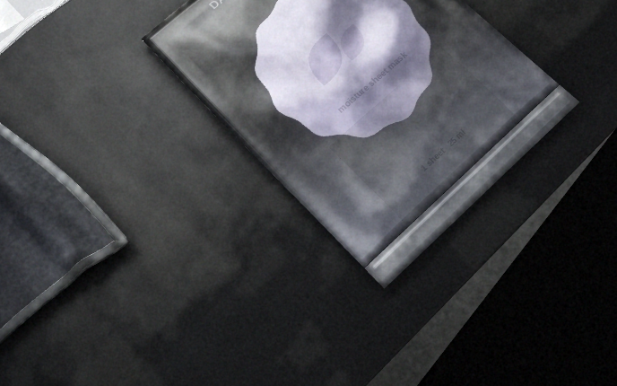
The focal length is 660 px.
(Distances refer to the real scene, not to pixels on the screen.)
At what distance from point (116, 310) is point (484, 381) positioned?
86.2 cm

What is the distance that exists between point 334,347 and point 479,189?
0.099 metres

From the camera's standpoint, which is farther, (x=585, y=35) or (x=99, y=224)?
(x=585, y=35)

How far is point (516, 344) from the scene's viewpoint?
1.060 m

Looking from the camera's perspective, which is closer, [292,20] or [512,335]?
[292,20]

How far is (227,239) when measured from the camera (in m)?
0.303

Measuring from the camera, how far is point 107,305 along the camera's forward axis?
0.293m

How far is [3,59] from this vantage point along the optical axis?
0.325 m

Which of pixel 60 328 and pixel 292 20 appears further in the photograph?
pixel 292 20

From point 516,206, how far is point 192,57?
0.171 meters

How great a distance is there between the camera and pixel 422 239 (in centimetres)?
30.1

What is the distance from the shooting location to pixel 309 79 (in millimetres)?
318

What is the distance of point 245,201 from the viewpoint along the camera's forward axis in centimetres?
30.8

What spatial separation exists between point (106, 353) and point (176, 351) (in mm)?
31

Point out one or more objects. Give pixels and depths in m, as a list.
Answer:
- face mask packet (401, 69): 0.321 m

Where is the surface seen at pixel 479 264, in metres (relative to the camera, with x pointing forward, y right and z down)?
(0.303, 0.078, 0.033)

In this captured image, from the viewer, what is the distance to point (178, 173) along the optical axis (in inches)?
12.24

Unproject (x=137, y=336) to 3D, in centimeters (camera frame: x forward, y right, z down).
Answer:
(28.9, -7.6, 6.4)
